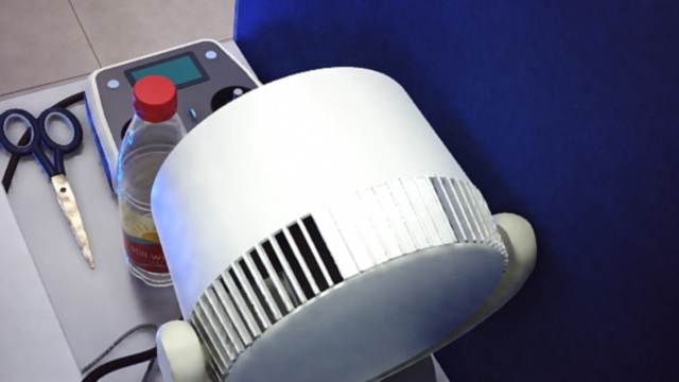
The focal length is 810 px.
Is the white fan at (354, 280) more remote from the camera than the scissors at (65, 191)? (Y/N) N
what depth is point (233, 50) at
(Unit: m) approx. 0.913 m
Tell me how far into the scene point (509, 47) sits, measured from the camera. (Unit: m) approx. 0.496 m
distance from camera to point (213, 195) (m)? approx. 0.461 m
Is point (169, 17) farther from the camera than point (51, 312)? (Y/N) Y
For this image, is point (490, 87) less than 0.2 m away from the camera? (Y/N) N
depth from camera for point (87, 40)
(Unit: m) approx. 1.884 m
